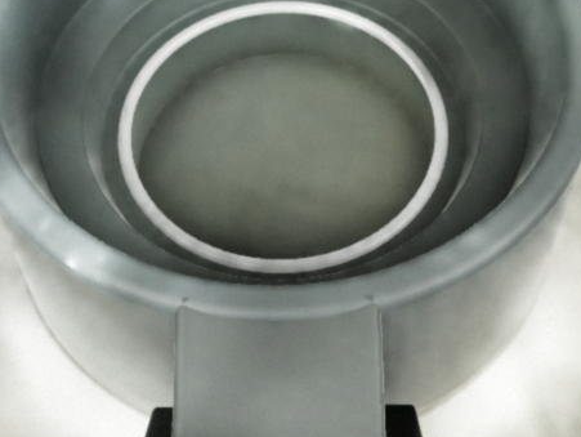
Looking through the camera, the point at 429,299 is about 72 millimetres away.
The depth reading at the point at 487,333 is 92 millimetres.
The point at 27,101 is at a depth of 97 millimetres.
